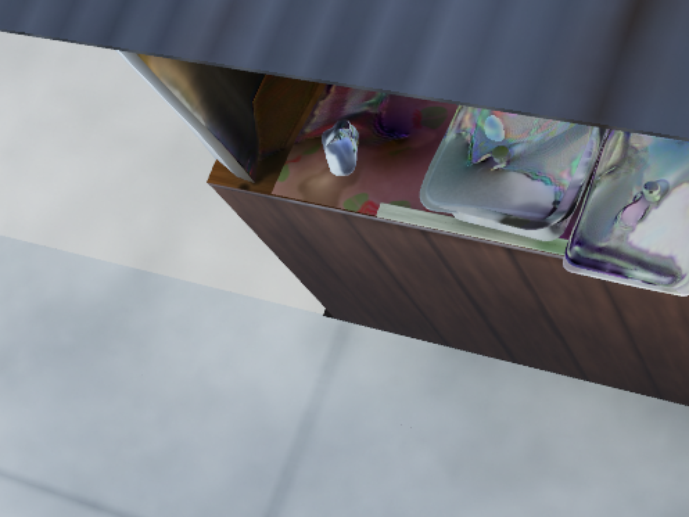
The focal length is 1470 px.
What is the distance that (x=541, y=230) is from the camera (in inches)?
115.17

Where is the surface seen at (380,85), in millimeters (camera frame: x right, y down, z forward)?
(39, -188, 1614)

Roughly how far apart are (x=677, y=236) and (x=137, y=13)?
54.42 inches

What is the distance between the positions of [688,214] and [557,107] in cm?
138.2

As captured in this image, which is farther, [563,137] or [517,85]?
[563,137]

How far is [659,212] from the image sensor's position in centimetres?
284.8

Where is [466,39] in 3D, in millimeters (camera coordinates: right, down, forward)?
(131, -235, 1599)

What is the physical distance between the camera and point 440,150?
302.8 cm

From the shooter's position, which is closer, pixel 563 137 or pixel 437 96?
pixel 437 96

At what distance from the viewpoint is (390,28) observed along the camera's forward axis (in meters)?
1.64

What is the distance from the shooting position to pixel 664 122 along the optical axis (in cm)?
147.5

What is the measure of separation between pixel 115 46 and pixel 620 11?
60.4 centimetres

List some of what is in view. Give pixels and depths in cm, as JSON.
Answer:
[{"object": "steel tray", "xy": [548, 232], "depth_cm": 293.1}]

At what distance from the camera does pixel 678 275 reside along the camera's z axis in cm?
278.8

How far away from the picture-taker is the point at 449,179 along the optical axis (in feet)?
9.79

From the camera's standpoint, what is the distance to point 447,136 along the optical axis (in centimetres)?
303.8

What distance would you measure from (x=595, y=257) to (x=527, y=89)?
1347 mm
